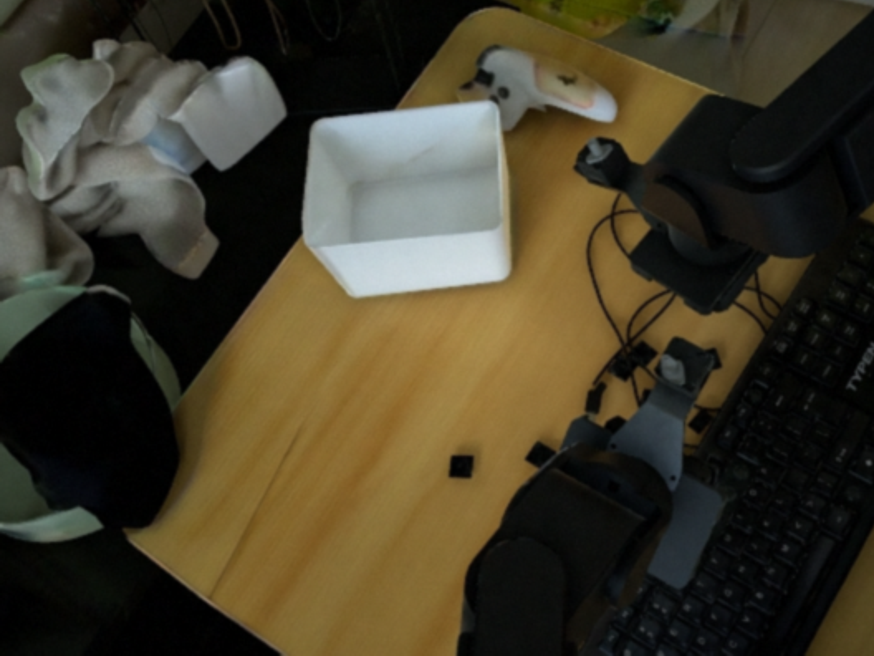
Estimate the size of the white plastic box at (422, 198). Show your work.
Actual size ~ 16.2 cm
Edge pixels: (302, 212), (508, 189)
Size in pixels = sqrt((508 - 302)**2 + (212 - 189)**2) = 207 px
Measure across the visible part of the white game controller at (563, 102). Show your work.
Actual size ~ 13.2 cm
Edge pixels: (470, 79), (615, 116)
Size in pixels = sqrt((615 - 470)**2 + (116 - 79)**2) = 150 px
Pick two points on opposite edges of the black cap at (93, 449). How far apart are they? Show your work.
Actual size ~ 18.3 cm
Edge pixels: (46, 319), (123, 528)
Size in pixels = sqrt((123 - 46)**2 + (528 - 319)**2) = 223 px
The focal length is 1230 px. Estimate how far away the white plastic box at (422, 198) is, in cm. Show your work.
Distance = focal length * actual size / size in pixels = 1230 * 16.2 / 207 = 96.3 cm
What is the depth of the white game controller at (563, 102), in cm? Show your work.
Distance = focal length * actual size / size in pixels = 1230 * 13.2 / 150 = 108.2 cm
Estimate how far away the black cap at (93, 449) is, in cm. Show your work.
Distance = focal length * actual size / size in pixels = 1230 * 18.3 / 223 = 100.9 cm
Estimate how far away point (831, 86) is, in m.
0.677
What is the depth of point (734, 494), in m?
0.887
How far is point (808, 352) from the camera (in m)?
0.925
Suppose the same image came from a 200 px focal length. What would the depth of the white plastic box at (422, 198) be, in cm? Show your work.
Distance = focal length * actual size / size in pixels = 200 * 16.2 / 207 = 15.7 cm
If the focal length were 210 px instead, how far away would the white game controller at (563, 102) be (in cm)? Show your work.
Distance = focal length * actual size / size in pixels = 210 * 13.2 / 150 = 18.5 cm
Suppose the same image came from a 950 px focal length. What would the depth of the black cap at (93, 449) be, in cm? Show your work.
Distance = focal length * actual size / size in pixels = 950 * 18.3 / 223 = 78.0 cm
